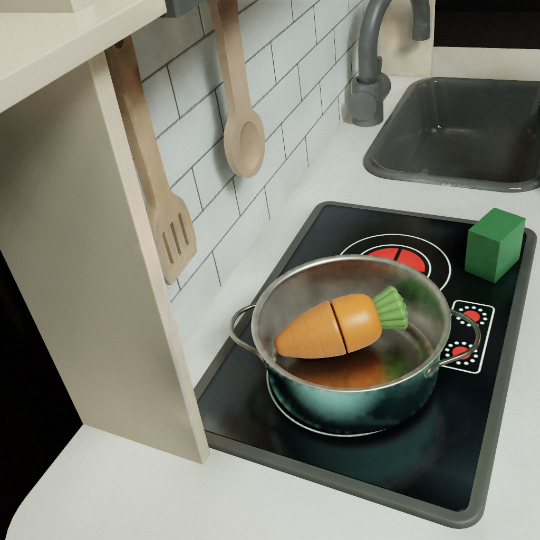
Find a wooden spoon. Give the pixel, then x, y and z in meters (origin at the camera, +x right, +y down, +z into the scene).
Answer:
(238, 145), at (-0.022, -0.089, 0.432)

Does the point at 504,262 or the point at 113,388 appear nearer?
the point at 113,388

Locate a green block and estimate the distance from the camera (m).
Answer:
(495,257), 0.442 m

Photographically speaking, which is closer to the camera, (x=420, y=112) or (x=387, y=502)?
(x=387, y=502)

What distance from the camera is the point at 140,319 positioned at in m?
0.297

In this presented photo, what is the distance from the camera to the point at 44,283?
313 millimetres

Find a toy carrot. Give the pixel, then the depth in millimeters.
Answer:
(306, 329), 397 millimeters

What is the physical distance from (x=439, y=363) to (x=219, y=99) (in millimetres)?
246

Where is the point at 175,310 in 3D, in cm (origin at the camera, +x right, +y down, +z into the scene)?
(-6.9, 3.0, 44.2)

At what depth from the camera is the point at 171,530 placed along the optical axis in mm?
339

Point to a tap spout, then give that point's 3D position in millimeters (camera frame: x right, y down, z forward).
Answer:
(366, 69), at (103, -215, 654)

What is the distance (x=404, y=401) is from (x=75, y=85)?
0.801 feet

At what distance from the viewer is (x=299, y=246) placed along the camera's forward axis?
1.716 feet

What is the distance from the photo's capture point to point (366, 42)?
2.091 ft

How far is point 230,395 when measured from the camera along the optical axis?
40.4 cm

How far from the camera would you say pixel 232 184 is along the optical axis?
0.491 meters

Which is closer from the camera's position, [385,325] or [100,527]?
[100,527]

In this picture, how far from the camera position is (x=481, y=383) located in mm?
386

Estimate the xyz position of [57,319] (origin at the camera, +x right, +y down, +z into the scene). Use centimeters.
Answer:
(-11.6, 2.7, 33.1)

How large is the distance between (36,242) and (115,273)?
0.044 meters

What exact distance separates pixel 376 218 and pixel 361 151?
0.132 meters
